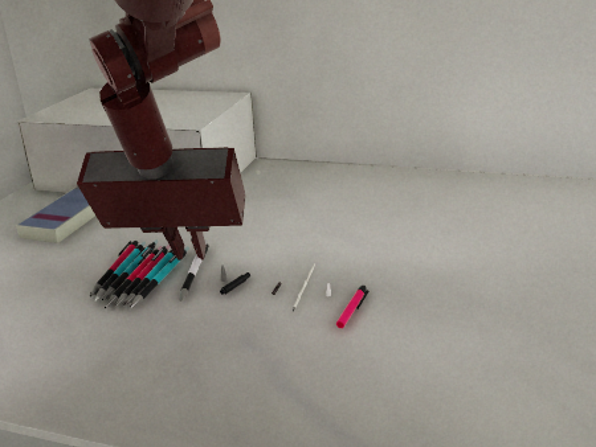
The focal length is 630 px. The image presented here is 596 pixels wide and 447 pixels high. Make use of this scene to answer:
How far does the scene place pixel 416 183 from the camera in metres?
1.024

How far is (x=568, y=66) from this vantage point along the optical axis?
944 mm

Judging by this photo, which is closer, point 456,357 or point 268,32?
point 456,357

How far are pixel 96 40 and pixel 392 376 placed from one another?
0.405 m

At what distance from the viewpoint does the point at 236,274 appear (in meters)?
0.792

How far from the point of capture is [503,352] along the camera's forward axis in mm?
633

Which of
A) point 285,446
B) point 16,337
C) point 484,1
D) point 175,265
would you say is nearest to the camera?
point 285,446

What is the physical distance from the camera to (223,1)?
1050 mm

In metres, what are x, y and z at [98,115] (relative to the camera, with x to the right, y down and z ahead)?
(-0.325, -0.176, 1.021)

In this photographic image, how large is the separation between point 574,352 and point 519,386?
0.270ft

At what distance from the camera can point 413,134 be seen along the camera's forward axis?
1058 millimetres

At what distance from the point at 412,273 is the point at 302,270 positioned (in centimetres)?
13.6

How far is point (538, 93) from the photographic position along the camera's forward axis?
97.3 cm

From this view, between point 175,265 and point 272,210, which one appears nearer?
point 175,265

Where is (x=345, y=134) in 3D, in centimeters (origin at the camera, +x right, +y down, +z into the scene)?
(8.1, -15.5, 109.3)

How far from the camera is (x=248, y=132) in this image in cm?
111.2

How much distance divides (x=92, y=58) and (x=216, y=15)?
0.895 feet
